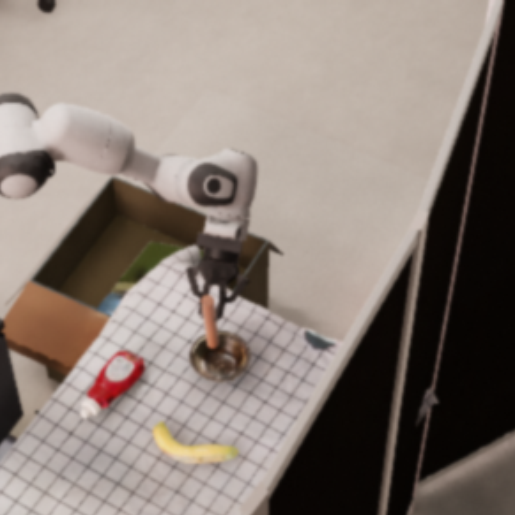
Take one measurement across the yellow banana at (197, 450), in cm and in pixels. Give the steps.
Actual size: about 15.8 cm
Edge pixels: (154, 435), (224, 460)
Size in the image = sqrt((224 - 154)^2 + (460 - 435)^2) = 74 px
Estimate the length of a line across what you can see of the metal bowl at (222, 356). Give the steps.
Actual size: about 13.2 cm
Edge pixels: (189, 356), (250, 356)
Size in the image = 250 - 189 = 61 px
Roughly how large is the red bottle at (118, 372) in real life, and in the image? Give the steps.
Actual size: about 14.1 cm
Edge pixels: (93, 399), (137, 354)
Size in the image = sqrt((137 - 93)^2 + (399 - 354)^2) = 63 px
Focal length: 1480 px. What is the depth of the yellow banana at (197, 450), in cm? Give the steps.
Distance = focal length * actual size / size in the image = 1480 * 15.8 / 74 = 316.0 cm
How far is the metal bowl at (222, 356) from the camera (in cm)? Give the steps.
Distance = focal length * actual size / size in the image = 1480 * 13.2 / 61 = 320.3 cm
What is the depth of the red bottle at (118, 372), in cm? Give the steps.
Distance = focal length * actual size / size in the image = 1480 * 14.1 / 63 = 331.2 cm
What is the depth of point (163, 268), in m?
3.410
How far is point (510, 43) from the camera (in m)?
2.642
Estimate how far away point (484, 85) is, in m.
2.589
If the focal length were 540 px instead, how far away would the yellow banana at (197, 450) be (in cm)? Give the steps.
Distance = focal length * actual size / size in the image = 540 * 15.8 / 74 = 115.3 cm
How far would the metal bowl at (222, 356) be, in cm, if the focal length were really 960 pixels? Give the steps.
Distance = focal length * actual size / size in the image = 960 * 13.2 / 61 = 207.7 cm
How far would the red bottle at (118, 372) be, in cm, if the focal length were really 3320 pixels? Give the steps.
Distance = focal length * actual size / size in the image = 3320 * 14.1 / 63 = 743.0 cm
